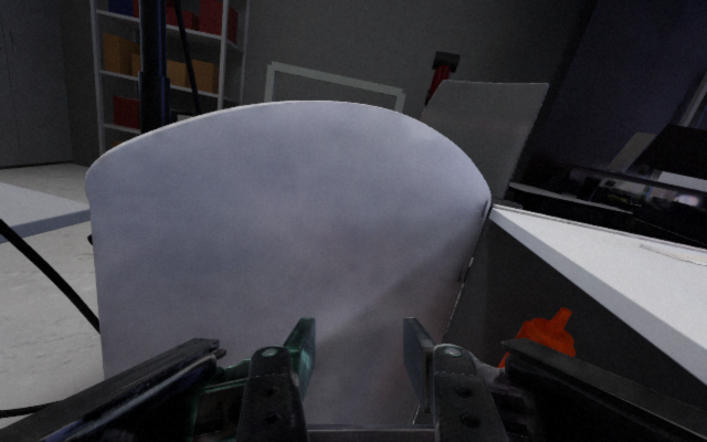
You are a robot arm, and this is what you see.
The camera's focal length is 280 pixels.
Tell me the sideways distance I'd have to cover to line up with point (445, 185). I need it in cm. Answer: 6.3 cm to the right
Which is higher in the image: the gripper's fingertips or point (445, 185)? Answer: point (445, 185)
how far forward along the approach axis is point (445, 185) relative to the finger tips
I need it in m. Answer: roughly 0.064 m
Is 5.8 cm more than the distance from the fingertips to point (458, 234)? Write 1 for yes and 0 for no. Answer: 0
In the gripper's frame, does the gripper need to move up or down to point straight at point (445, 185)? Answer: up
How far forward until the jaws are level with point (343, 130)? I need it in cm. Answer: roughly 0.8 cm
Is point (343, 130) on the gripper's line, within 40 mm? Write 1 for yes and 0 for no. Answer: 0
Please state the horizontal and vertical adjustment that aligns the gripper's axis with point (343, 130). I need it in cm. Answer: 0.8 cm to the left, 10.2 cm up
